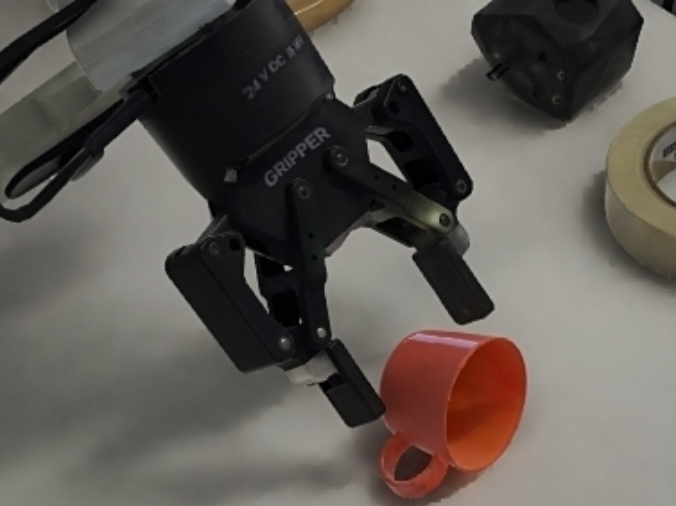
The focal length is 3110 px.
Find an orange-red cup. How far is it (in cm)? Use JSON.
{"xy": [424, 393], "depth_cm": 126.9}
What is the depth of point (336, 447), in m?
1.310
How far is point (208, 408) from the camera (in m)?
1.328
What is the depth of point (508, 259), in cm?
139.7
